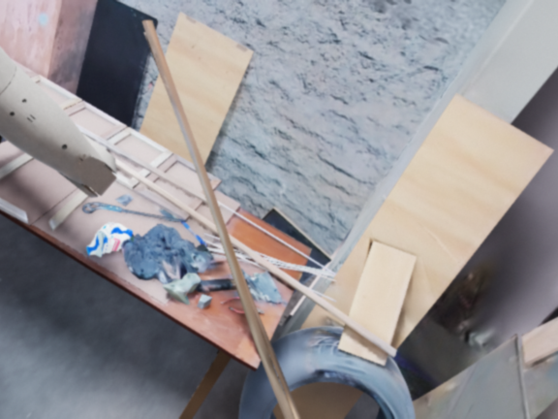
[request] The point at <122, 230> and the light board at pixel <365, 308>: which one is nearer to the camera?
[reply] The point at <122, 230>
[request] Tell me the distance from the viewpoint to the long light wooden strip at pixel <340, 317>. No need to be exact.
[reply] 1.6 m
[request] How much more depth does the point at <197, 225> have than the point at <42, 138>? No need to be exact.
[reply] 0.8 m
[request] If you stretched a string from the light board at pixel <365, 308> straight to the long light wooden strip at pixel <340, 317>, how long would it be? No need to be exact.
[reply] 0.1 m
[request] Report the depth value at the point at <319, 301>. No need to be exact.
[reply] 1.6 m
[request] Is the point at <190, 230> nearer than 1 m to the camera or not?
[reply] No
